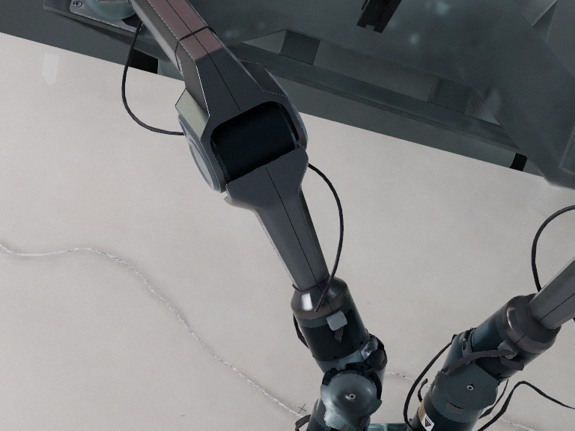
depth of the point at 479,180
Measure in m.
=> Around 1.64 m.
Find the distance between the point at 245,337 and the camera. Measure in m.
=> Around 1.58 m.
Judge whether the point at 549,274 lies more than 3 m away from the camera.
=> No.
